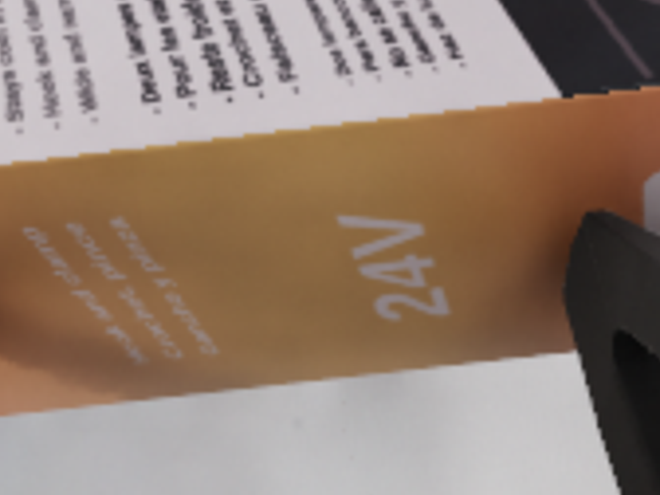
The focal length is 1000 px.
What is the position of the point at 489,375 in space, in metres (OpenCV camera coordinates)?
(0.041, 0.033, 0.265)

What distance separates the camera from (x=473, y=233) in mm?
118

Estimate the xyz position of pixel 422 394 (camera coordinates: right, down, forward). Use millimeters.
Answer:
(23, 37, 263)

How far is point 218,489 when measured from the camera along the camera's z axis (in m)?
0.252

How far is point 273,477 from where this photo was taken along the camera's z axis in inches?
9.99

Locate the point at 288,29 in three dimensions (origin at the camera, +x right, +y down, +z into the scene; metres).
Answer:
(-0.005, -0.024, 0.108)

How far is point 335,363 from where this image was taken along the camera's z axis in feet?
0.459

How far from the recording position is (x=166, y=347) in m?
0.132

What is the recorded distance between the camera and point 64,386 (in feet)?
0.451

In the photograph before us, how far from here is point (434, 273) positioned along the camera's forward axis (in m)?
0.124

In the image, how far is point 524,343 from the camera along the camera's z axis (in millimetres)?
141

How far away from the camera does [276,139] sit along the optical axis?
100mm

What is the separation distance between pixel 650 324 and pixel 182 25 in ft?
0.190
